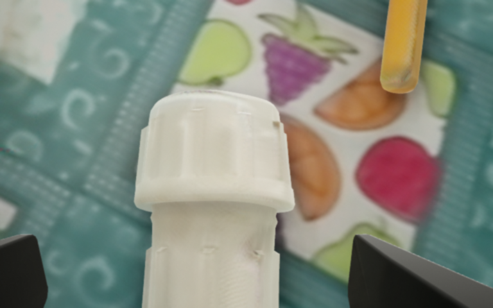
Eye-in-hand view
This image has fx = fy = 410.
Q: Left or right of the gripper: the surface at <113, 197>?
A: Looks like left.
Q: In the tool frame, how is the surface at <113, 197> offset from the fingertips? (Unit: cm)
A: The gripper should go 3.2 cm left, 1.2 cm down and 4.9 cm forward.
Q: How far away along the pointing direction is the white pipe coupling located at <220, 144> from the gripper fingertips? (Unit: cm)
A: Approx. 2.2 cm.
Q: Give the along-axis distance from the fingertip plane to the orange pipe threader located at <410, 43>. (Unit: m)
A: 0.058 m forward.
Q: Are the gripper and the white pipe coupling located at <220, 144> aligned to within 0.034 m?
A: Yes
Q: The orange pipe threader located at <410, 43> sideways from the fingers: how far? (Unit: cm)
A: 5.8 cm right, approximately.
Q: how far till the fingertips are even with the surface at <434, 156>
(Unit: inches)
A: Estimated 2.3 in.
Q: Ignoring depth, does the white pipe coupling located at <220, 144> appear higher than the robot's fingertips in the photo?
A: Yes.
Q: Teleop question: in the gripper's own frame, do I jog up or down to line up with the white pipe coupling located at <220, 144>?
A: It's up.
